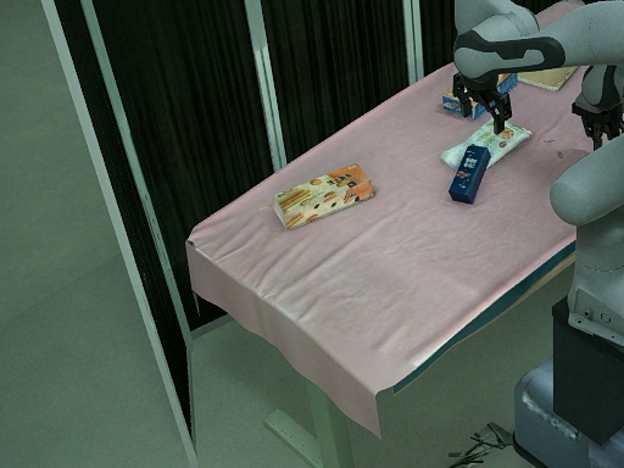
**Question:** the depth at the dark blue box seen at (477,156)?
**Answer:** 2.82 meters.

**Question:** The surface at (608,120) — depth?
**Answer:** 2.68 meters.

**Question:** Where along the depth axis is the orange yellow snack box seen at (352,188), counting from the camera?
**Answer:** 2.80 meters.

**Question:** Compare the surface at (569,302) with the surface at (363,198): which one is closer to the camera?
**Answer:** The surface at (569,302).

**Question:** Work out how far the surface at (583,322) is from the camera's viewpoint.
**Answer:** 2.40 meters.

